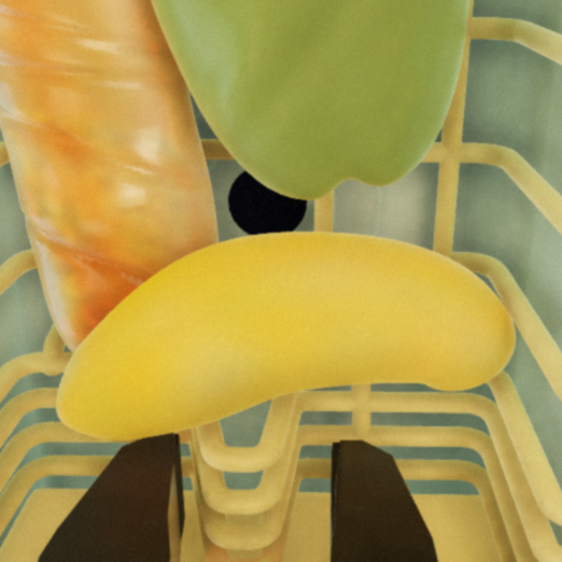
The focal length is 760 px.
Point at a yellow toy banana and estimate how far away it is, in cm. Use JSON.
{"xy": [424, 318], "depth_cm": 13.0}
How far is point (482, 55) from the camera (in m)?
0.153
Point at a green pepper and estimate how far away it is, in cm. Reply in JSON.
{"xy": [336, 15], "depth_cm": 10.0}
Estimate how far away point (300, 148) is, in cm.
11.1
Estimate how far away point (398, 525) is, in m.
0.125
